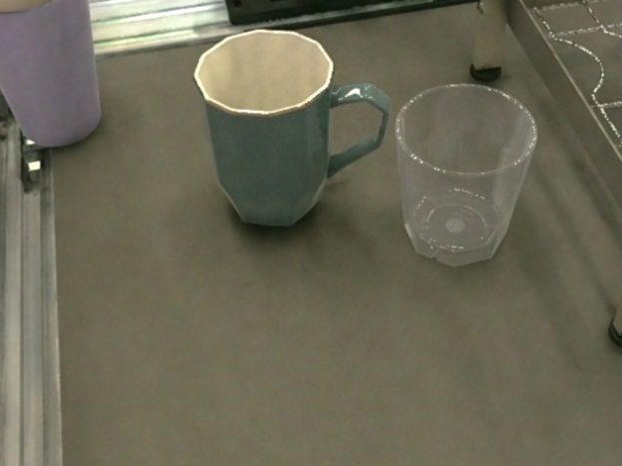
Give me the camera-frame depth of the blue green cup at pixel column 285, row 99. 661mm
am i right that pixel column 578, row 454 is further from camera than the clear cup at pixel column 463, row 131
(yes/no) no
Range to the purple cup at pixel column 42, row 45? 647mm
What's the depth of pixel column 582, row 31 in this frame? 719mm
